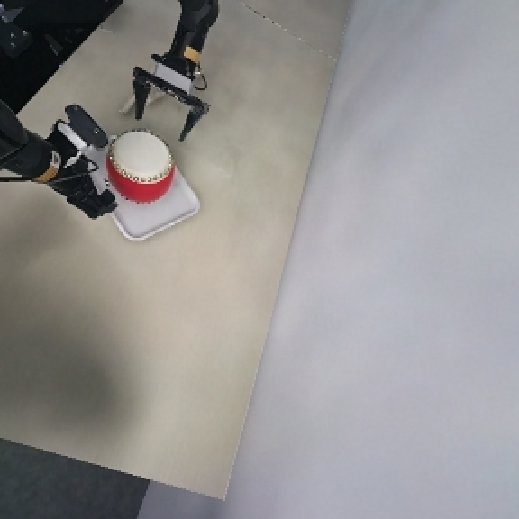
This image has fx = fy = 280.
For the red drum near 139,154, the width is 13.1 cm.
